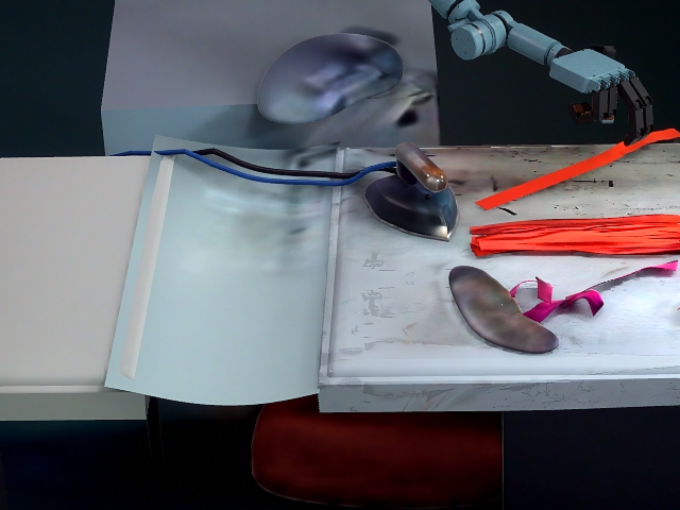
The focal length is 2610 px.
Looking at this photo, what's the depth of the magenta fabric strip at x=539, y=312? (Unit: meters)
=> Somewhere near 4.15 metres.
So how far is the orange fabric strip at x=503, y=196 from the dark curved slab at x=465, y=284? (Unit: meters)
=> Best guess: 0.30 metres.
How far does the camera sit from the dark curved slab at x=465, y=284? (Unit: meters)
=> Roughly 4.22 metres from the viewpoint.
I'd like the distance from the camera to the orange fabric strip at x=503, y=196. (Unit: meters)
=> I'd estimate 4.47 metres.
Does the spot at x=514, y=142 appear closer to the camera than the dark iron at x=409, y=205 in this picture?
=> No.
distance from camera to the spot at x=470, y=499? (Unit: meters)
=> Roughly 5.04 metres.
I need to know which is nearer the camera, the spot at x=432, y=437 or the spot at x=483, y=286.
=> The spot at x=483, y=286 is closer to the camera.
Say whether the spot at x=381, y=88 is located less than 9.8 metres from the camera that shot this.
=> Yes.
